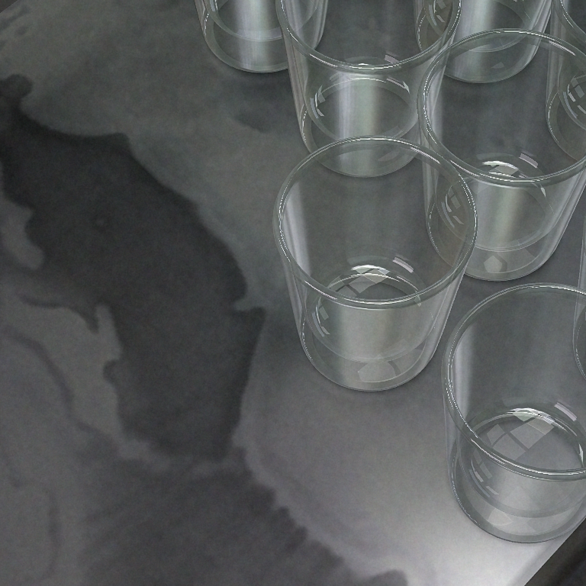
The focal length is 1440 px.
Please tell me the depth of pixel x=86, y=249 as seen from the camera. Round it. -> 43 cm
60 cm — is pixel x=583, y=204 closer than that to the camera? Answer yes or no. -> yes
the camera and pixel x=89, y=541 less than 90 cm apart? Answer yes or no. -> yes
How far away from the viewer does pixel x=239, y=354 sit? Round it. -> 41 cm
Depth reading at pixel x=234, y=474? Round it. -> 39 cm
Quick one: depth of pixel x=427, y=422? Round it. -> 40 cm
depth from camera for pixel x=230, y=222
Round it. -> 44 cm
